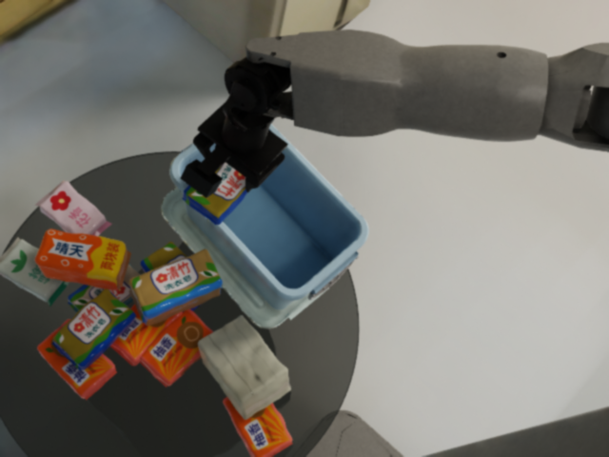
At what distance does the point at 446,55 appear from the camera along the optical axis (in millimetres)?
771

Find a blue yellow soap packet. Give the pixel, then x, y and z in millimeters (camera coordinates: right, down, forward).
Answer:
(104,331), at (-300, 154, 1067)

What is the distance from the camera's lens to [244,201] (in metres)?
1.247

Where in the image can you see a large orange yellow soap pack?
(70,252)

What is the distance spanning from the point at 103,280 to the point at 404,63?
1.898ft

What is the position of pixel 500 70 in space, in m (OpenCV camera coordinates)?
(0.206, -0.166, 0.753)

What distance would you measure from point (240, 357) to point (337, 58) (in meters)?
0.493

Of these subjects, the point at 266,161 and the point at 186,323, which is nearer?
the point at 266,161

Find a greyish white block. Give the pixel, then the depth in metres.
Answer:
(234, 345), 1.084 metres

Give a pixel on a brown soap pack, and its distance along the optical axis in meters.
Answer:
[178, 281], 1.075 meters

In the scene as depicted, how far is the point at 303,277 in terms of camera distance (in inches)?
47.69

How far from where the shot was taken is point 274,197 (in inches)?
49.18

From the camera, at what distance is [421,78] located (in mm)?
768

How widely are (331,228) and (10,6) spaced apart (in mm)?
1093

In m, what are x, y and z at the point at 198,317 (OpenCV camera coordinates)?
(-0.168, 0.141, 1.132)

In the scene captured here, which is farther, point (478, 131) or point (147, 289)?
point (147, 289)

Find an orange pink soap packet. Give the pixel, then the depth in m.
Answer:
[174, 344], 1.108 m

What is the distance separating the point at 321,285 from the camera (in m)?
1.055

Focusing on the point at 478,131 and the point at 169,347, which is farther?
the point at 169,347

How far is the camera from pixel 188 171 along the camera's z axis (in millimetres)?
885

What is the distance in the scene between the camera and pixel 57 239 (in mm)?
1078

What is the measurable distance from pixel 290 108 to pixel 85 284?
47.1 cm
